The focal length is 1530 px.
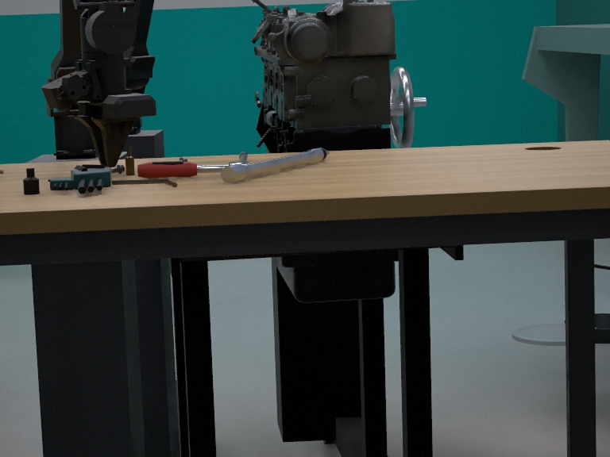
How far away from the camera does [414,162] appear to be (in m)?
2.106

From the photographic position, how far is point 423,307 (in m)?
2.361

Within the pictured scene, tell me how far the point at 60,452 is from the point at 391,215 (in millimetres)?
893

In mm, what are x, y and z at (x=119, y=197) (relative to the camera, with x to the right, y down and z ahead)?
(-221, -37, 1823)

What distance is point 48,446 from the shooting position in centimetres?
239.3

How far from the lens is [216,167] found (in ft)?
6.607

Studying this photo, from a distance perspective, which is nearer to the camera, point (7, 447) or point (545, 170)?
point (545, 170)

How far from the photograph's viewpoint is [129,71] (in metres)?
2.783

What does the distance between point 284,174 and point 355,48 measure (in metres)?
0.467

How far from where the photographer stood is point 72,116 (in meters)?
2.360

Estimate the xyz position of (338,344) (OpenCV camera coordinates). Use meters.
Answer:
(0.069, 0.237, 3.105)

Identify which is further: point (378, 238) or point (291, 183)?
point (291, 183)

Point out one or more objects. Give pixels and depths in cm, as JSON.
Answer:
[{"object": "engine component", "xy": [361, 36], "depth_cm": 241.4}, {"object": "teal allen key holder", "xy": [92, 174], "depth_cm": 192.2}, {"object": "black socket adapter", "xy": [28, 182], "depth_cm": 187.9}, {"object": "small bent allen key", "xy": [172, 183], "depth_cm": 190.8}, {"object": "red-handled ratchet", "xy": [146, 173], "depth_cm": 199.3}]

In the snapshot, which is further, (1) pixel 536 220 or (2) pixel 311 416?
(2) pixel 311 416

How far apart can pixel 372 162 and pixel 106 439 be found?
25.23 inches

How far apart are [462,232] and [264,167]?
33.8 cm

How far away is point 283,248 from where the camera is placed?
176.7cm

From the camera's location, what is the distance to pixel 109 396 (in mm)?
2379
